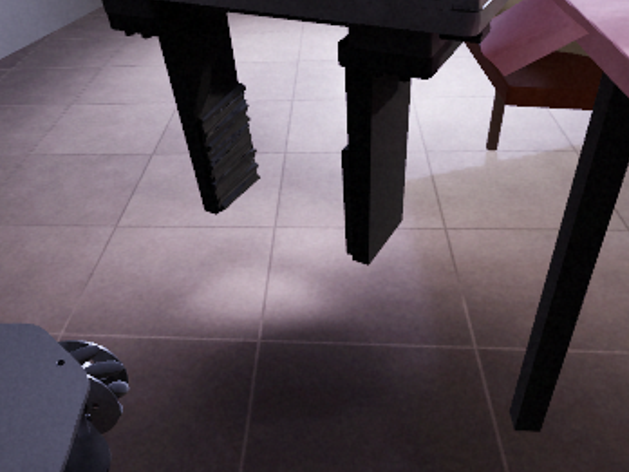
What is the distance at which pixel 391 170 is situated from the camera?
0.222 meters

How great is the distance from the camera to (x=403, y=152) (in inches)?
8.94

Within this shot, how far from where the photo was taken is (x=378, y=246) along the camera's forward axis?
23.6 centimetres

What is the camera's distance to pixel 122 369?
3.606ft

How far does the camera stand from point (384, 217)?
0.757ft

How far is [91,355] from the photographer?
1059mm

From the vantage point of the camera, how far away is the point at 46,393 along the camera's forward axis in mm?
810

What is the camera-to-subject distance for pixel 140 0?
0.668ft

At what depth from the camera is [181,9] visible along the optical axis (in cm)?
21.1
